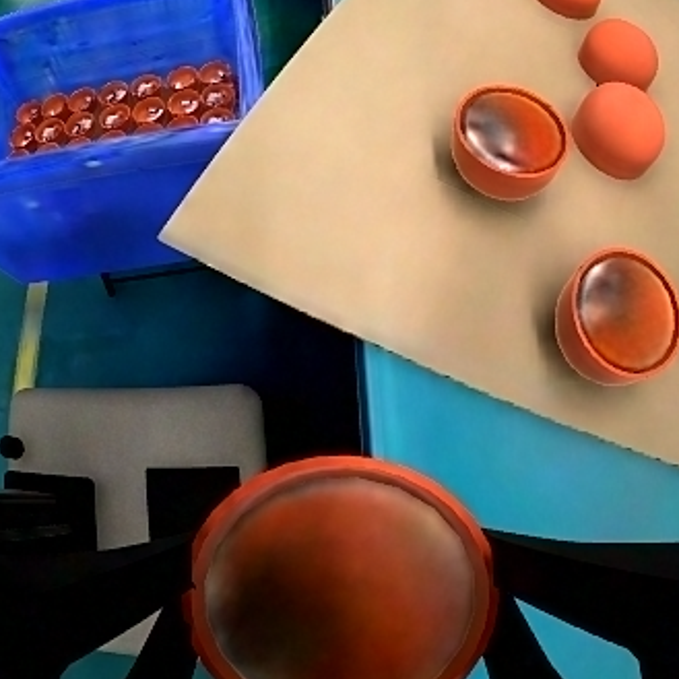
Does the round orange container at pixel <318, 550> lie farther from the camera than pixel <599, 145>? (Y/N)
N
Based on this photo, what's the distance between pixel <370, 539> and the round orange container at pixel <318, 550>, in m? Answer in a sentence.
Pixel <370, 539> and the round orange container at pixel <318, 550> sit about 0.009m from each other.
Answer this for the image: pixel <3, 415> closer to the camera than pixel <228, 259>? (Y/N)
N
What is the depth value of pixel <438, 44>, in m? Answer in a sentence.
The range from the camera to pixel <438, 44> is 0.255m.
